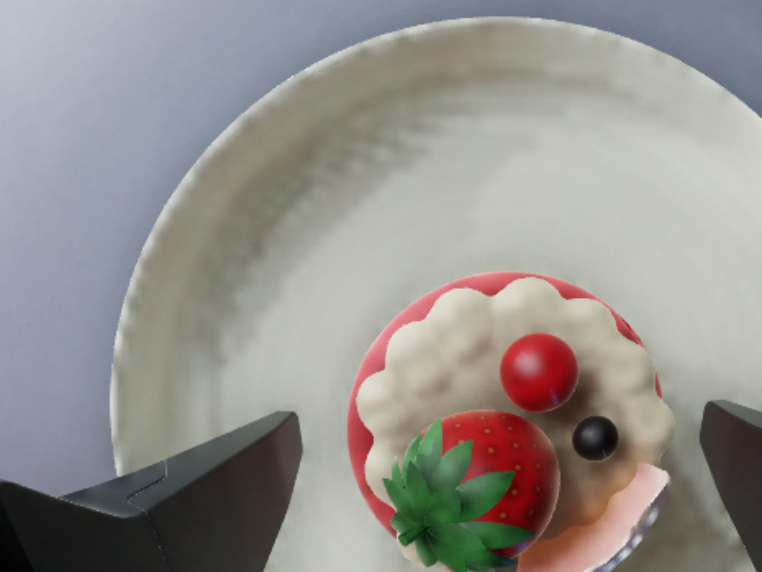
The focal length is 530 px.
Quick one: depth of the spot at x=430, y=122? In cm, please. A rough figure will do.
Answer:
That's 14 centimeters.
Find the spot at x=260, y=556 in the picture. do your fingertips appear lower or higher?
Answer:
In the picture, the fingertips appear higher than the spot at x=260, y=556.
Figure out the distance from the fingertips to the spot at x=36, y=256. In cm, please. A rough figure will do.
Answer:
Approximately 17 centimeters.
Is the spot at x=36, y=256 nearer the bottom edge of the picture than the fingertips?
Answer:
No.
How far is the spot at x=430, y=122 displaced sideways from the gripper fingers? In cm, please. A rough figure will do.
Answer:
Looks like 2 centimeters to the left.
